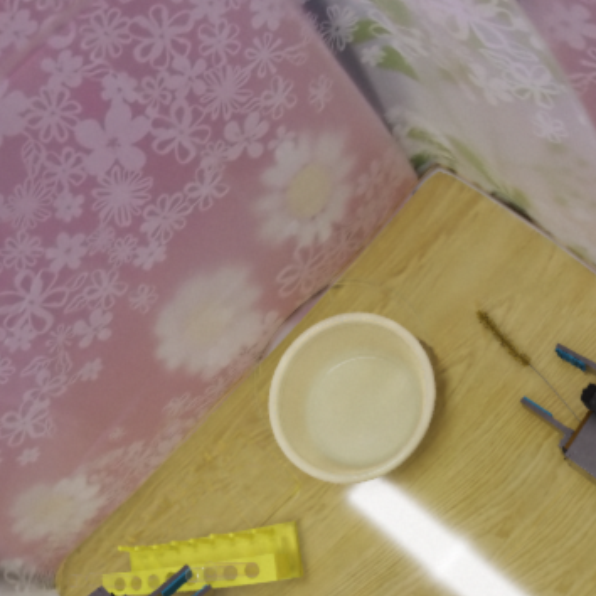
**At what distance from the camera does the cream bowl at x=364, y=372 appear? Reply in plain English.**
The distance from the camera to the cream bowl at x=364, y=372 is 78.7 cm.

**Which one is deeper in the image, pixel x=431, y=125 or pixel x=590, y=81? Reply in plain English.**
Between pixel x=590, y=81 and pixel x=431, y=125, the object deeper in the scene is pixel x=431, y=125.

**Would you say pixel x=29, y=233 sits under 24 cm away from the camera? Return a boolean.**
false

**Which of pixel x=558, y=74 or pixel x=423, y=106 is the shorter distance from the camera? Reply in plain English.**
Between pixel x=558, y=74 and pixel x=423, y=106, the one more in the foreground is pixel x=558, y=74.

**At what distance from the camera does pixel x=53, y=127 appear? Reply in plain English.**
The depth of pixel x=53, y=127 is 44.9 cm.

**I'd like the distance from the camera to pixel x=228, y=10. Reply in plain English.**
Pixel x=228, y=10 has a depth from the camera of 49.1 cm.

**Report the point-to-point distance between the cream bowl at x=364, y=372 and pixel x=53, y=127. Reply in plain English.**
In the real scene, the cream bowl at x=364, y=372 and pixel x=53, y=127 are separated by 53.4 cm, point to point.

